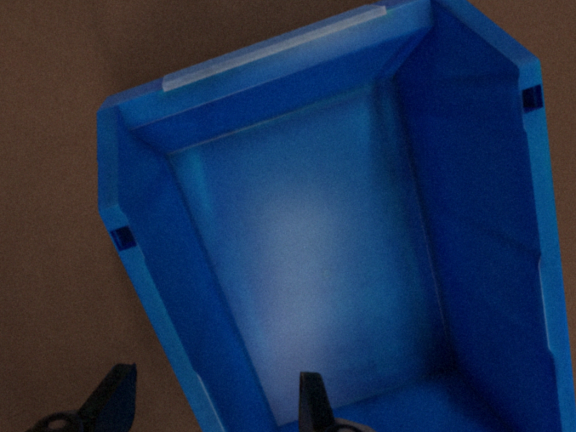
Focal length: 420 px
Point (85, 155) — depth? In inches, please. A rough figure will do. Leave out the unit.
14
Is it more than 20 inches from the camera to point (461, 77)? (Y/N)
N
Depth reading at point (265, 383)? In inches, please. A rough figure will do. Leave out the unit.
17
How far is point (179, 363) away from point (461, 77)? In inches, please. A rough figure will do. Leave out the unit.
10
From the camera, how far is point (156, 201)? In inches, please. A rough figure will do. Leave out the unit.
11
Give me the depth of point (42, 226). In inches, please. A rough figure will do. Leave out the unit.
14
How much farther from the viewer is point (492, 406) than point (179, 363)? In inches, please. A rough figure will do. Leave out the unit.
6
